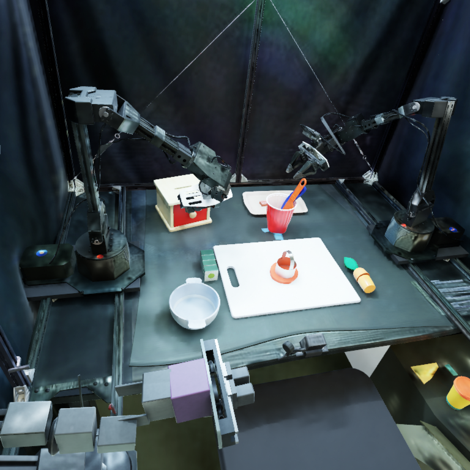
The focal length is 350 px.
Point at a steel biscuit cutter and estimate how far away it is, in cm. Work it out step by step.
Position in the image: (284, 274)
Edges: (277, 261), (296, 267)
Size in pixels = √((296 - 277)² + (267 - 261)²) = 20 px
Physical size ≈ 5.6 cm
Depth = focal length × physical size / size in pixels = 350 × 5.6 / 20 = 98.0 cm
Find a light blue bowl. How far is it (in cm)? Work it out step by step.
Position in the image: (196, 311)
Edges: (176, 322), (211, 287)
Size in pixels = √((211 - 176)² + (322 - 287)²) = 49 px
Physical size ≈ 12.3 cm
Depth = focal length × physical size / size in pixels = 350 × 12.3 / 49 = 87.9 cm
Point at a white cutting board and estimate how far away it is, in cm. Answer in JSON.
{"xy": [259, 294], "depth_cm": 92.7}
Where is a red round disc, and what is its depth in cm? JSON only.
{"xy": [281, 280], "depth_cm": 96.2}
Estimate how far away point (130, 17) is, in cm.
96.6
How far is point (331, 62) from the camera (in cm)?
117.0
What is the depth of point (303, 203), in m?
1.30
